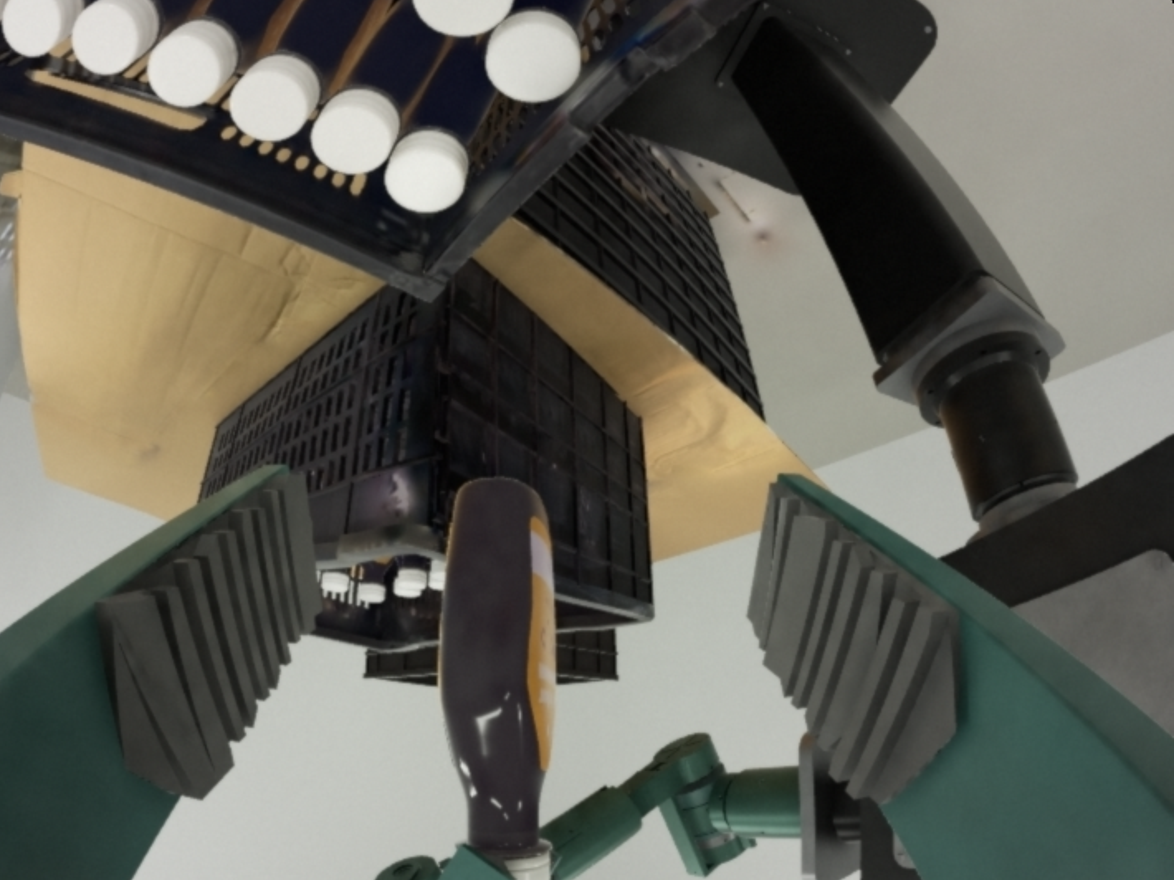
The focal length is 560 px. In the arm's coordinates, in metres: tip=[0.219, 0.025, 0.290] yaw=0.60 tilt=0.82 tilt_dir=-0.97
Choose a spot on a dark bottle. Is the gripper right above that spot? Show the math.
Dark bottle: at (506, 665)
Going straight down, the gripper lands at: (536, 48)
Error right in the picture ≈ -0.008 m
Error up in the picture ≈ -0.116 m
Picture right, in the arm's axes = (cos(yaw), sin(yaw)) = (cos(0.60), sin(0.60)) = (0.825, 0.565)
Picture up, in the arm's axes = (-sin(yaw), cos(yaw)) = (-0.565, 0.825)
Move = error right × picture right + error up × picture up = -0.008 × (0.825, 0.565) + (-0.116) × (-0.565, 0.825) = (0.059, -0.100) m
Goal = tip + move = (0.219, 0.025) + (0.059, -0.100) = (0.278, -0.075) m
Distance to move = √(0.059² + (-0.100)²) = 0.116 m
Lined up (within 0.02 m)? 0.116 ≥ 0.02, so no
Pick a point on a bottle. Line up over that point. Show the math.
Bottle: at (359, 106)
Going straight down, the gripper lands at: (536, 48)
Error right in the picture ≈ -0.073 m
Error up in the picture ≈ -0.023 m
Picture right, in the arm's axes = (cos(yaw), sin(yaw)) = (cos(0.60), sin(0.60)) = (0.825, 0.565)
Picture up, in the arm's axes = (-sin(yaw), cos(yaw)) = (-0.565, 0.825)
Move = error right × picture right + error up × picture up = -0.073 × (0.825, 0.565) + (-0.023) × (-0.565, 0.825) = (-0.047, -0.060) m
Goal = tip + move = (0.219, 0.025) + (-0.047, -0.060) = (0.172, -0.035) m
Distance to move = √((-0.047)² + (-0.060)²) = 0.076 m
Lined up before the move (within 0.02 m)? 0.076 ≥ 0.02, so no
